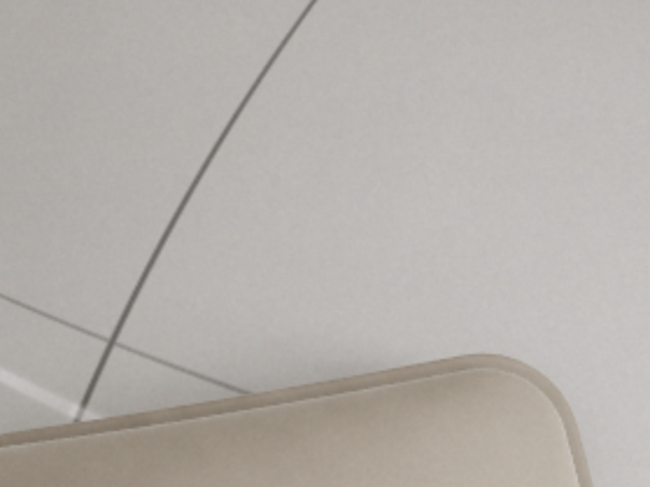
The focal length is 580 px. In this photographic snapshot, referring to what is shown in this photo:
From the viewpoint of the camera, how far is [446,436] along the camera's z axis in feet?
0.570

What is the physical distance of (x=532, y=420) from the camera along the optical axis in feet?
0.598

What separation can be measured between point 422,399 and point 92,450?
124 millimetres

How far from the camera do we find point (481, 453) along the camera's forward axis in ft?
0.555

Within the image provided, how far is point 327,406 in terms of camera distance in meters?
0.199

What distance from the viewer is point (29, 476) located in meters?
0.187

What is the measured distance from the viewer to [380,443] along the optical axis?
176 mm

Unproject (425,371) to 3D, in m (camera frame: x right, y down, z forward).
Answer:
(0.040, 0.051, 0.225)

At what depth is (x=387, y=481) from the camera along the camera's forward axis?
0.166 m

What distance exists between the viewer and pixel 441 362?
0.227m

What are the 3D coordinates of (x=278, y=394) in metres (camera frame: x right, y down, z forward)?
(-0.019, 0.060, 0.228)

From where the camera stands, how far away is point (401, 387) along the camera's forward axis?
20.4 cm

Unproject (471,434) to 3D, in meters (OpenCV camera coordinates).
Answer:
(0.046, 0.061, 0.174)
